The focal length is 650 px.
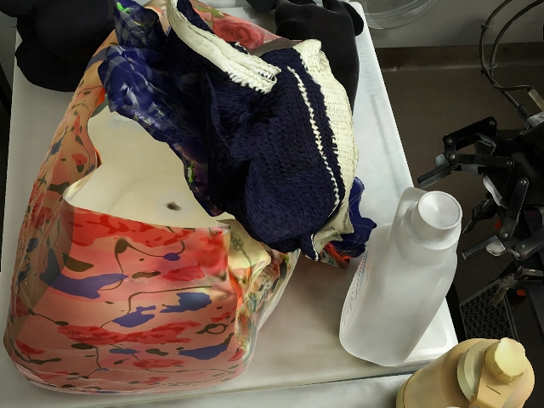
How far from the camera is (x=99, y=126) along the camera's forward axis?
0.874 metres

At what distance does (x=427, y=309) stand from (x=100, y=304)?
345 mm

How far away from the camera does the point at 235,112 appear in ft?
2.412

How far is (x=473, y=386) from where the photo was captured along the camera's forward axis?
0.626 meters

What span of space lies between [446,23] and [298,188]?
196.5 cm

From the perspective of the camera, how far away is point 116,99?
2.381 feet

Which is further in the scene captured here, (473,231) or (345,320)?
(473,231)

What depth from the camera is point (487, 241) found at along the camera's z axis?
652 mm

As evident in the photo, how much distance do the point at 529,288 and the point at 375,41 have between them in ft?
4.631

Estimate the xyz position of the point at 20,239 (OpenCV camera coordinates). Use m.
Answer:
(-0.322, 0.045, 0.830)

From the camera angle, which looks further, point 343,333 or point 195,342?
point 343,333

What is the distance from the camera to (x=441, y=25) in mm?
2485

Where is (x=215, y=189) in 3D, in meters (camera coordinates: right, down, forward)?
(-0.063, -0.016, 0.716)

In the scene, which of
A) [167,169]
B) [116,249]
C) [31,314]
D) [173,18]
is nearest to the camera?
[116,249]

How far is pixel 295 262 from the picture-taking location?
88.6 centimetres

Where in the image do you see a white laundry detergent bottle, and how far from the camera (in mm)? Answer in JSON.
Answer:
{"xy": [389, 305], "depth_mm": 709}

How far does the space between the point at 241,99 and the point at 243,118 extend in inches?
0.96

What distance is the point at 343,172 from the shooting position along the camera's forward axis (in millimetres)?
833
